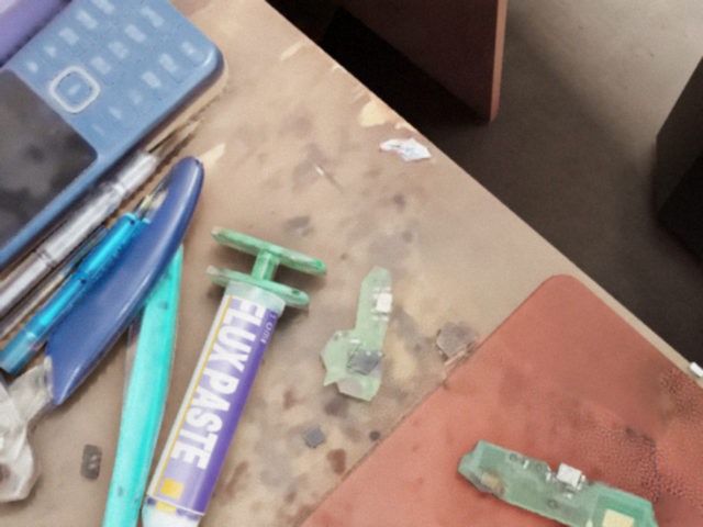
Input: Can you measure the flux paste syringe @ (213, 385) to the small green circuit board @ (355, 377)?
Output: Approx. 44 mm.
Input: From this vantage point, how far off is the small green circuit board @ (355, 377)?
Output: Approx. 317 mm.
Input: How far is the blue pliers @ (119, 302) to the teal toothbrush @ (155, 316)?
Output: Approx. 12 mm.
Input: What's the depth to point (178, 221)?
Output: Approx. 318 mm.
Input: how far away is the flux paste syringe @ (213, 385) from the camera in this shot
Output: Approx. 303 mm.
Input: Please report the distance between the lens and the blue pliers @ (119, 302).
Output: Approx. 314 mm.
Input: Can you tell how far the teal toothbrush @ (155, 316) is from the camera?
Output: Approx. 319 mm.
Input: Kindly provide the distance between point (9, 136) and point (88, 188).
Output: Approx. 32 mm.
